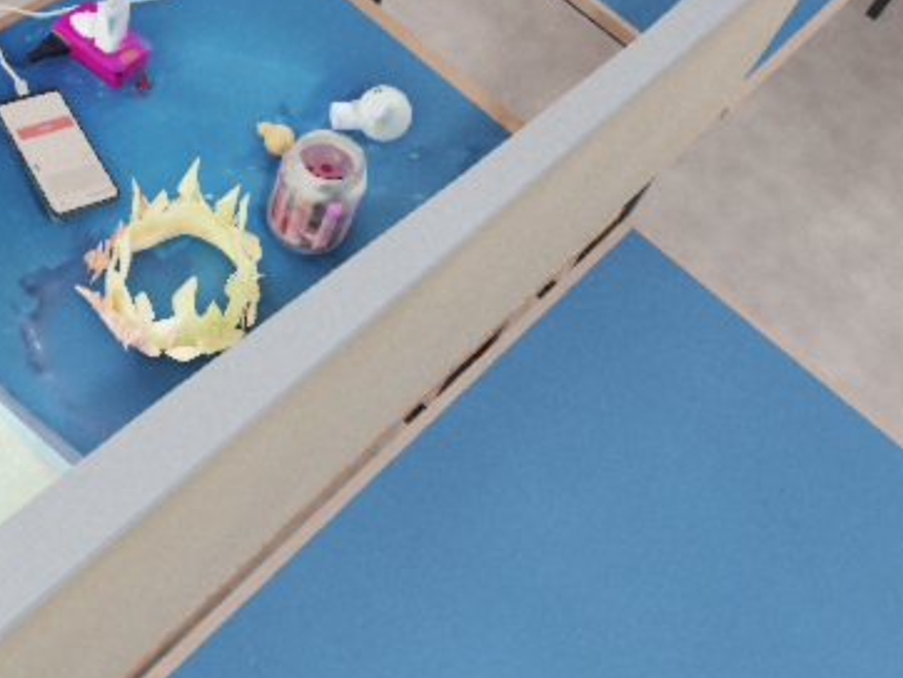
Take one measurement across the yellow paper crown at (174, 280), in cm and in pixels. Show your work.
Physical span ~ 18.6 cm
Endpoints: (133, 346), (232, 189)
Span in pixels = sqrt((232 - 133)**2 + (346 - 189)**2) = 186 px
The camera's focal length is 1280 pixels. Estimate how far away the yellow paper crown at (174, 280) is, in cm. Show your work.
Depth = focal length * physical span / span in pixels = 1280 * 18.6 / 186 = 128.0 cm
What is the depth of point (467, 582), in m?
1.198
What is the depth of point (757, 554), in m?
1.302
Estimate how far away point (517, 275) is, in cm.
125.6
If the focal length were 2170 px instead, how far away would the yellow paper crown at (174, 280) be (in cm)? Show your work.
Depth = focal length * physical span / span in pixels = 2170 * 18.6 / 186 = 217.0 cm
